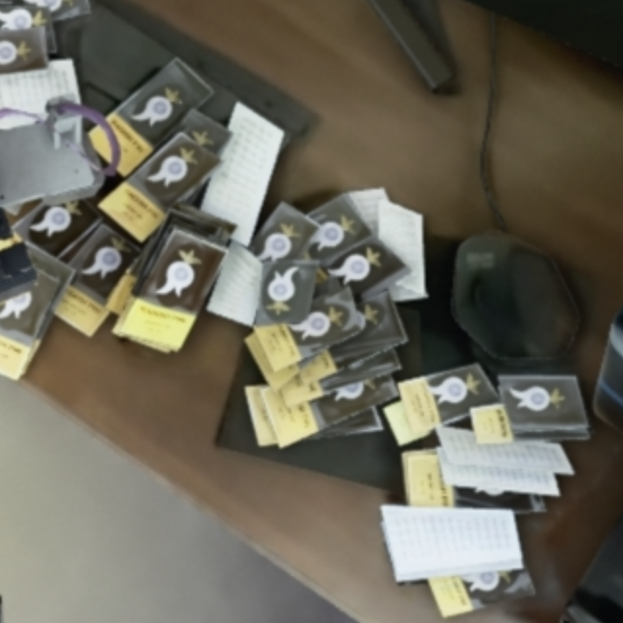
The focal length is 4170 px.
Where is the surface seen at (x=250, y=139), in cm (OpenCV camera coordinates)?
(-4.6, -13.0, 314.2)

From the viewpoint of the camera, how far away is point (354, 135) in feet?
10.392

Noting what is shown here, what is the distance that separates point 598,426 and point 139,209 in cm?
37.9

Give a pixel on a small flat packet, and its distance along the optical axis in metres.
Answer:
[452,602], 3.036 metres

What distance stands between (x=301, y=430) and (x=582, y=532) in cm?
22.0

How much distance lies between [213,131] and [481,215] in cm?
21.2

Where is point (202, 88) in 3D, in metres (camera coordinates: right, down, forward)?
(-0.083, -0.169, 3.156)

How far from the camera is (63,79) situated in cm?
314.7

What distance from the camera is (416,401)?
3086 mm

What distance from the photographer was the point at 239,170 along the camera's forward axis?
10.281ft

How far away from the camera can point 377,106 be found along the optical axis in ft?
10.420

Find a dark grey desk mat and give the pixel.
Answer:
(360, 456)

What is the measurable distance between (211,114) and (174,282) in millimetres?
148

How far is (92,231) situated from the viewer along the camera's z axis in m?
3.138

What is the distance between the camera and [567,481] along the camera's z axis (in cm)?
307.7

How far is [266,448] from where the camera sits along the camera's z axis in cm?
307.9
